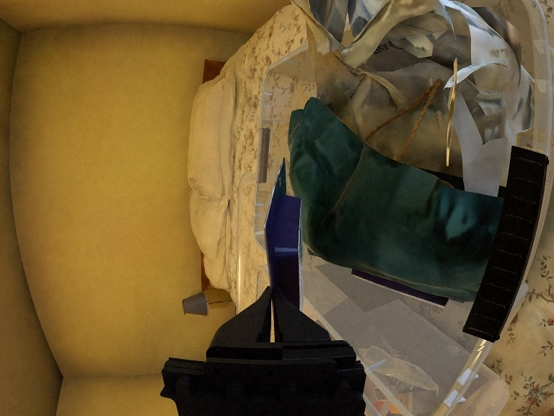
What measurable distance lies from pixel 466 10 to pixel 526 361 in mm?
456

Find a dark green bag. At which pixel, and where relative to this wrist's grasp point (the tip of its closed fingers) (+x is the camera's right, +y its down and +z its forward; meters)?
(351,188), offset (0.067, -0.077, 0.047)

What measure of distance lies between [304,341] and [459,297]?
0.233 meters

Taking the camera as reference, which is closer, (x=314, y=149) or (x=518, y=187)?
(x=518, y=187)

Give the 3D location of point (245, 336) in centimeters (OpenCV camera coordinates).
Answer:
(-1.4, 5.6, 10.9)

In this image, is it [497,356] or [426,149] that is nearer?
[426,149]

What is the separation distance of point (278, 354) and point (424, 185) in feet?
0.441

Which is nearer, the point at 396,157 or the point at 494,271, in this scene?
the point at 494,271

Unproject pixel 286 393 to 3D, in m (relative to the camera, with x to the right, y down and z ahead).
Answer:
(0.003, 0.066, 0.083)

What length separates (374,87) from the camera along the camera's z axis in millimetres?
289

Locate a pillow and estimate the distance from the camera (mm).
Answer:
[205,113], 1560 mm

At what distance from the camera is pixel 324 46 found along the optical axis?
11.67 inches

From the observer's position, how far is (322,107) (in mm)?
319

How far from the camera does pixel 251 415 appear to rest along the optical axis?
0.274 feet

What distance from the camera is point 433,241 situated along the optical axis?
0.506 ft

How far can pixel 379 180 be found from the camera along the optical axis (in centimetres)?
20.1

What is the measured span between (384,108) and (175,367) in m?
0.298

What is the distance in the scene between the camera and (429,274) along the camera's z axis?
0.177 metres

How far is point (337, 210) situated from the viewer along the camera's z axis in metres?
0.250
